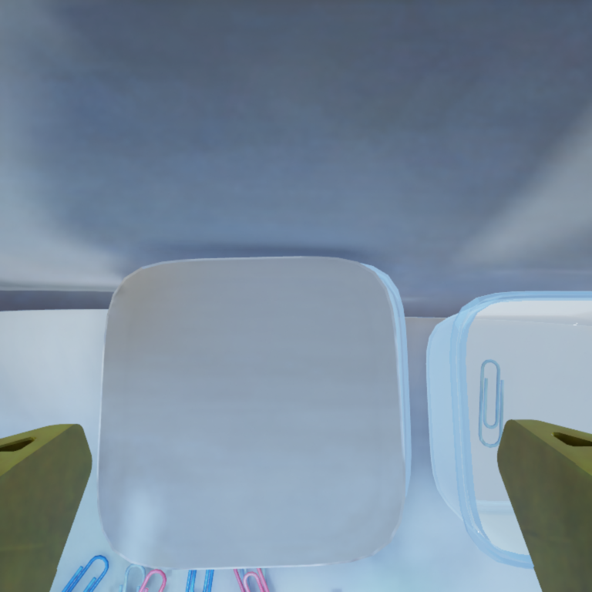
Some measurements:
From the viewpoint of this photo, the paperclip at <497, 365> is 15.4 centimeters away.
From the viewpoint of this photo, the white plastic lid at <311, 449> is 10.9 centimeters away.
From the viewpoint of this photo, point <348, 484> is 10.8 centimeters away.
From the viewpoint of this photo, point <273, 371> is 11.2 centimeters away.
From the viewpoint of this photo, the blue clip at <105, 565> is 14.4 centimeters away.
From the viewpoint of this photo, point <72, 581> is 14.3 centimeters away.
